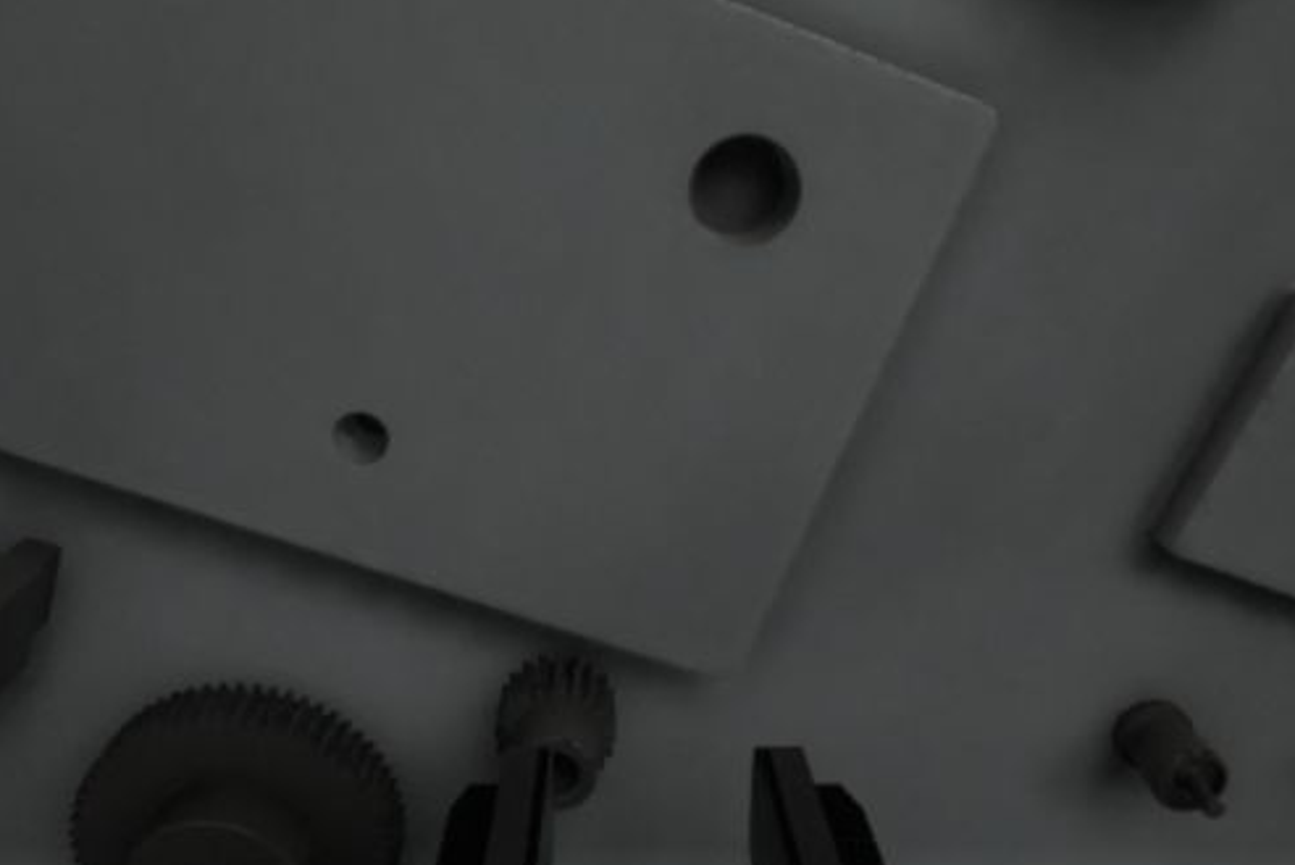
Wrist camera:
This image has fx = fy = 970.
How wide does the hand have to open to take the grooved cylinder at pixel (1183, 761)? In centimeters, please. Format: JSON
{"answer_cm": 1.4}
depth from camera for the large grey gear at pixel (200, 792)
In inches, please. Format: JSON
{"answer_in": 7.0}
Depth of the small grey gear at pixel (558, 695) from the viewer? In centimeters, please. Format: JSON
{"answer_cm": 17.6}
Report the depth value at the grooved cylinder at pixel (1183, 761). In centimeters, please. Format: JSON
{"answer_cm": 17.7}
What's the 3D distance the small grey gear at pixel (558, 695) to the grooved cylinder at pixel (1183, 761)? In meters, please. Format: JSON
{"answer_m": 0.115}
